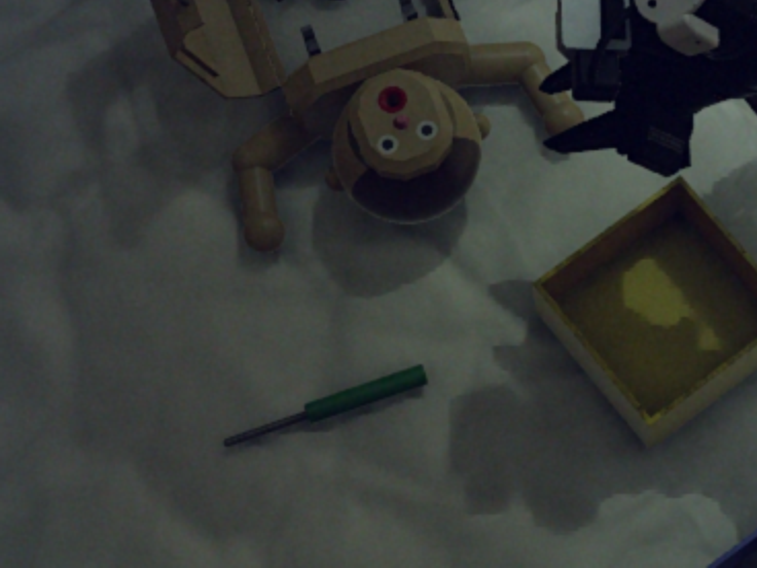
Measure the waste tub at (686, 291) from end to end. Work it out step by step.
Real span ≈ 13.7 cm
Endpoints: (602, 232), (730, 388)
Apparent span = sqrt((730 - 602)^2 + (388 - 232)^2) = 202 px
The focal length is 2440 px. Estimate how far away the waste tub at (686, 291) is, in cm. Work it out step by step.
Distance = focal length * real span / apparent span = 2440 * 13.7 / 202 = 165.5 cm
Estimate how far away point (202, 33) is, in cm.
171.3
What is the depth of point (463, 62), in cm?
171.4
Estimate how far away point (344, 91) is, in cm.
168.7
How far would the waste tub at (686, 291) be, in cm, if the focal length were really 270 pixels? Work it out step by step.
Distance = focal length * real span / apparent span = 270 * 13.7 / 202 = 18.3 cm
